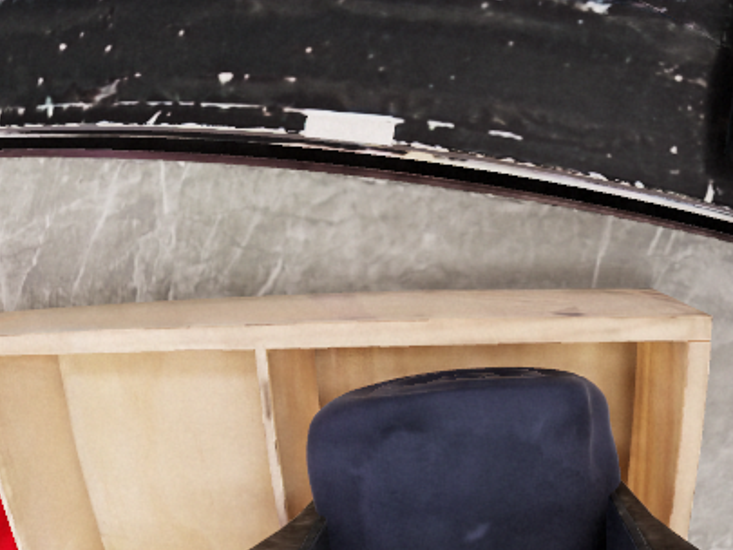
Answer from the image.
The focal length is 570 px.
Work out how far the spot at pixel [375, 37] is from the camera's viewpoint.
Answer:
Around 177 mm
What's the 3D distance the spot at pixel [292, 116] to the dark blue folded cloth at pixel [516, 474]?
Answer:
Around 132 mm
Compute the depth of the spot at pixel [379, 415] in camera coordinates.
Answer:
Around 113 mm
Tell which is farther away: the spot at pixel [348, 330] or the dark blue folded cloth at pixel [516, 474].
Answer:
The spot at pixel [348, 330]
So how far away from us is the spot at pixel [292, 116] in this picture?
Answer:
Around 185 mm
